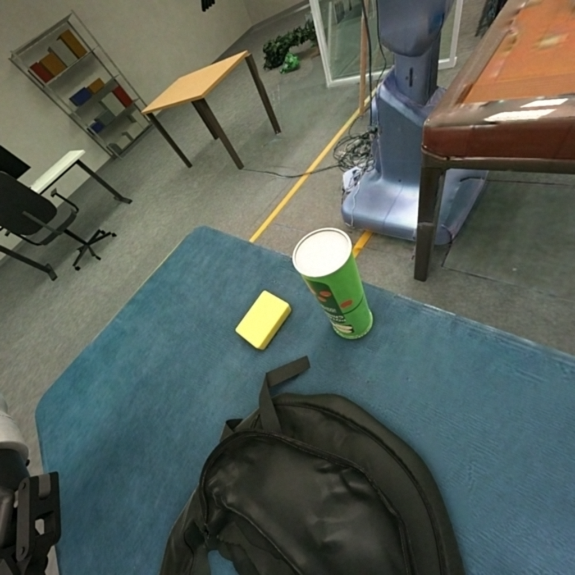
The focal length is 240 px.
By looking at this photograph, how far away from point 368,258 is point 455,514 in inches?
48.58

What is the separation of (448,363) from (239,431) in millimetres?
302

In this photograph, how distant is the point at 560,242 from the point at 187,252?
1555 millimetres

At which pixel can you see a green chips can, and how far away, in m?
(318, 264), 0.262 m

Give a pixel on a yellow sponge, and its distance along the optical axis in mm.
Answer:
(256, 328), 465 mm

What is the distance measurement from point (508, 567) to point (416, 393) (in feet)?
0.544

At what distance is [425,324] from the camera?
373 mm

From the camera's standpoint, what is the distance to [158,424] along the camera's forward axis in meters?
0.474

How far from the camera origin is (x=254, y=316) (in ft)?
1.579

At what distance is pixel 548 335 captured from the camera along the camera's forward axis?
89.8cm

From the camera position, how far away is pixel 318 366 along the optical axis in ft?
1.333

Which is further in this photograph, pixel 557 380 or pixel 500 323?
pixel 500 323

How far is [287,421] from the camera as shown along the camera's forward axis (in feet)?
1.179

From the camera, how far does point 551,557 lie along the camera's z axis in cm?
22.7

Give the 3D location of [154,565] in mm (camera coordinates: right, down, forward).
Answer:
(-200, 418, 354)

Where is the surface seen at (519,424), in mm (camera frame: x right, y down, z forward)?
(275, 163, 279)

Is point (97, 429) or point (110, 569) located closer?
point (110, 569)

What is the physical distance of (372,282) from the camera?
1.295 m

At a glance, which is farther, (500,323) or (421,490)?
(500,323)
